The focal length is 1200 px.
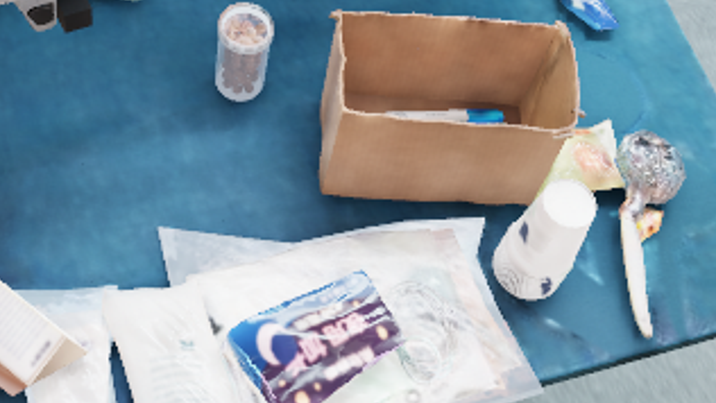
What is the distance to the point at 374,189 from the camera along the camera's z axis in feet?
4.11

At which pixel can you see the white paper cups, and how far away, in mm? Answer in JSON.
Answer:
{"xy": [531, 243], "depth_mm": 1165}

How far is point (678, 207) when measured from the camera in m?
1.33

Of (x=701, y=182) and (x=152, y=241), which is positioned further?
(x=701, y=182)

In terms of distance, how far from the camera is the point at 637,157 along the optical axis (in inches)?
50.61

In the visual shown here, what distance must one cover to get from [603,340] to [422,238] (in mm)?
216

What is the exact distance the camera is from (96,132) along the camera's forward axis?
1.25 meters

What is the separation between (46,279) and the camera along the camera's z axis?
3.828ft

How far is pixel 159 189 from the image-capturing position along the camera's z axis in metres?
1.23

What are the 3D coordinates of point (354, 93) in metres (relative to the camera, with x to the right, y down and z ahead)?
(-0.004, -0.119, 1.325)

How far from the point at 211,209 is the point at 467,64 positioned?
31.2cm

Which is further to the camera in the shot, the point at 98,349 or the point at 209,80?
the point at 209,80

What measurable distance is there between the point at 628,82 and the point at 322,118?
1.228 feet

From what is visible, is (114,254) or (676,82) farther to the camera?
(676,82)

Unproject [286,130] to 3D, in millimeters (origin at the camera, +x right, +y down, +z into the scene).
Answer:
(-77, -77, 1293)

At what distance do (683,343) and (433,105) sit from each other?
37.3cm

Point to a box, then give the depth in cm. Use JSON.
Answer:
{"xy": [501, 159], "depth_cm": 120.6}

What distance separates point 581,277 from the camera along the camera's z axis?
4.147 feet

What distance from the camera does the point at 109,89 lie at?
50.47 inches
